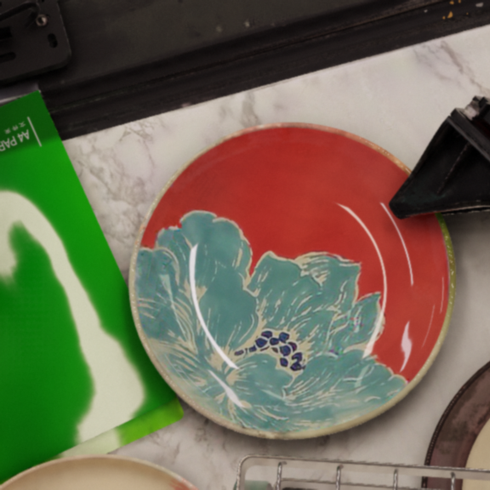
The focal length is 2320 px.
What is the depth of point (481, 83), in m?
1.614
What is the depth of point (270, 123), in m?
1.581
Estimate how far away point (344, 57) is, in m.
1.630
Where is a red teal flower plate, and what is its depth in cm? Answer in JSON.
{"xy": [324, 271], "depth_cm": 157.5}
